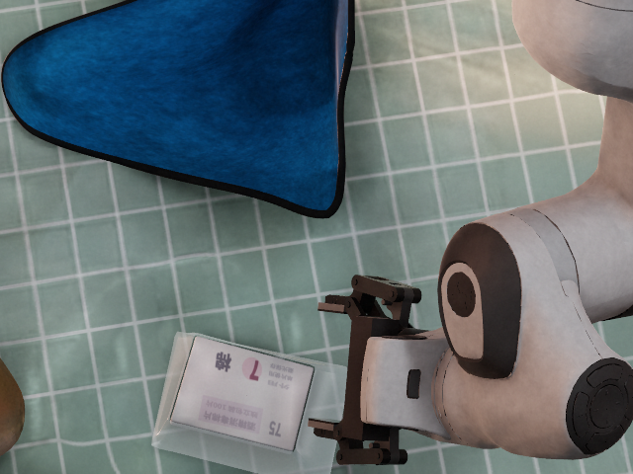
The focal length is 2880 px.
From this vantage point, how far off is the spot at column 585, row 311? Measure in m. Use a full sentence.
Along the camera's viewing axis, the spot at column 585, row 311 is 2.02 m out.

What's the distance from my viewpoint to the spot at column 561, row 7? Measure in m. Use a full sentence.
From the look of it, the spot at column 561, row 7 is 1.88 m from the camera.

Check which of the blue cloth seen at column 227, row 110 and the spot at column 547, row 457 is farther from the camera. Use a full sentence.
Of the blue cloth seen at column 227, row 110 and the spot at column 547, row 457, the one farther from the camera is the blue cloth seen at column 227, row 110.

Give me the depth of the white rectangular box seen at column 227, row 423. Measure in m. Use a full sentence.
The white rectangular box seen at column 227, row 423 sits 2.34 m from the camera.

